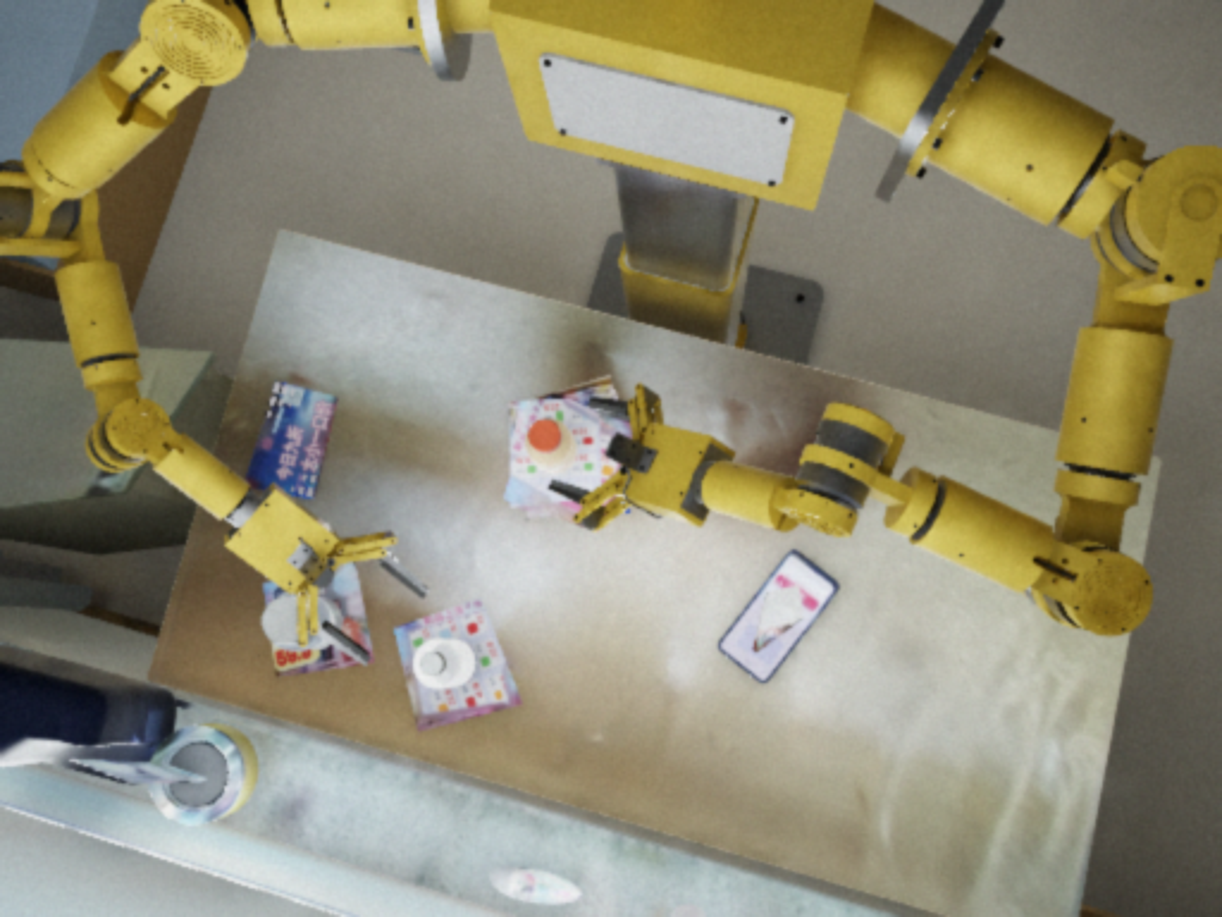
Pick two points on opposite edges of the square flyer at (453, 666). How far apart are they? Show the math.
Real size ≈ 14.1 cm
Edges: (436, 613), (470, 718)
Size in the image = √((470 − 436)² + (718 − 613)²) = 110 px
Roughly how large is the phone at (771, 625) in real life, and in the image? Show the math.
Real size ≈ 16.0 cm
Edges: (740, 665), (817, 566)
Size in the image = √((817 − 740)² + (665 − 566)²) = 125 px
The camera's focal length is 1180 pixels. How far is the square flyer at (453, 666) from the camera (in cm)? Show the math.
Depth = focal length × real size ÷ size in the image = 1180 × 14.1 ÷ 110 = 151.3 cm
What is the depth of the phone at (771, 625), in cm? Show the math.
Depth = focal length × real size ÷ size in the image = 1180 × 16.0 ÷ 125 = 151.0 cm
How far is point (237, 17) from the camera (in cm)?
105.7
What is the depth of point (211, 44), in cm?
106.6
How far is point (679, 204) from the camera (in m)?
1.310
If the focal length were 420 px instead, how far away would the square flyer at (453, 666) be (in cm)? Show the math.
Depth = focal length × real size ÷ size in the image = 420 × 14.1 ÷ 110 = 53.8 cm
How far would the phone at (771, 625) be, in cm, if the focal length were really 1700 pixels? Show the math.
Depth = focal length × real size ÷ size in the image = 1700 × 16.0 ÷ 125 = 217.6 cm
